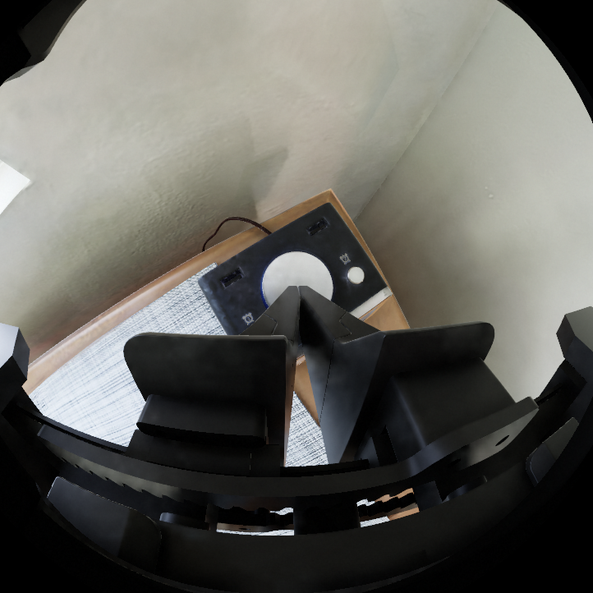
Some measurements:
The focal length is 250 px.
- Is the gripper going to be short of point (401,62) even after moving 0.2 metres in the direction it points?
- no
- How much must you move, and which ways, to put your fingers on point (94,114)?
- left by 0.123 metres, up by 0.104 metres and forward by 0.037 metres
- In the direction the gripper is pointing, how far off is point (377,75)?
- 0.145 metres
- How should I move, left or right, to get my gripper in line with point (401,62)?
- right
- How much lateral travel brings the tool tip in line with point (377,75)?
- right by 0.092 metres
